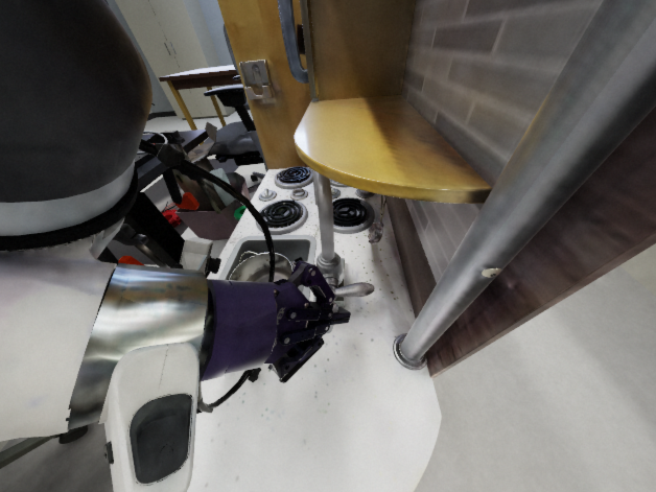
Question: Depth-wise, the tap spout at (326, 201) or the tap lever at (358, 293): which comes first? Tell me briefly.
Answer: The tap spout, it seems.

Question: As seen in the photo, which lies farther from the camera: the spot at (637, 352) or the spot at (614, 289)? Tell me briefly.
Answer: Probably the spot at (614, 289).

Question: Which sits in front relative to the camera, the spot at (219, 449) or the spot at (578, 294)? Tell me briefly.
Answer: the spot at (219, 449)

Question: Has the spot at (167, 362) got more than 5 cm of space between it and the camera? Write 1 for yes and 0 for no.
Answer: 1

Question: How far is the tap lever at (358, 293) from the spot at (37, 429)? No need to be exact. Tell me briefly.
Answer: Roughly 26 cm.

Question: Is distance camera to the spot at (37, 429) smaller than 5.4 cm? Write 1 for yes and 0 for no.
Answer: 0

